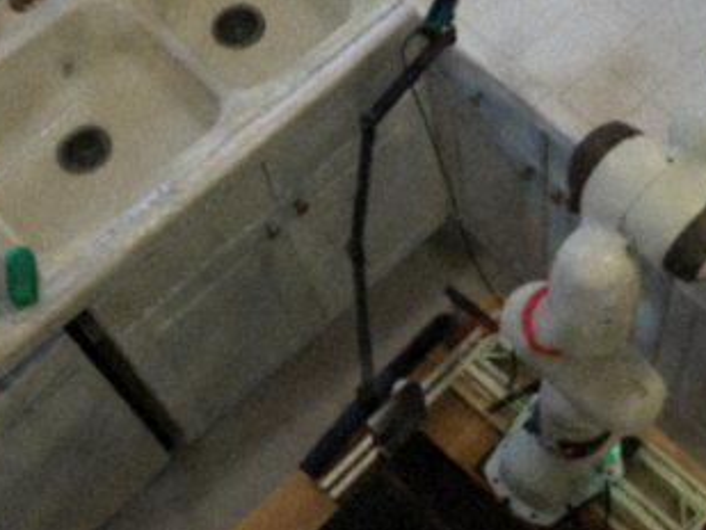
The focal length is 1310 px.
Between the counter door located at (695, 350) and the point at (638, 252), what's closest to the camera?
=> The point at (638, 252)
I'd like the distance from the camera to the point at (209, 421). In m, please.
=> About 2.93 m
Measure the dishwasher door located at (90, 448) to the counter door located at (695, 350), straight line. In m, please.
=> About 1.21 m
